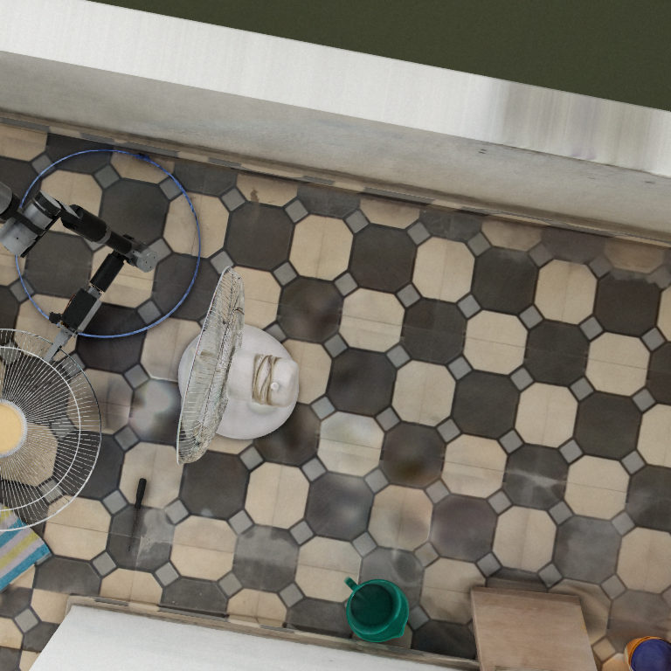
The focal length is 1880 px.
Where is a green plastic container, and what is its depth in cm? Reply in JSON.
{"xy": [387, 613], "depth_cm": 442.1}
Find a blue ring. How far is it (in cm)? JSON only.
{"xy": [141, 155], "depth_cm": 442.5}
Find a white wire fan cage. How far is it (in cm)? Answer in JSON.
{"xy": [8, 446], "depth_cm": 406.4}
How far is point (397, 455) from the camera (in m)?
4.445
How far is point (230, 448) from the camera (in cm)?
441.7
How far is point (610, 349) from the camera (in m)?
4.497
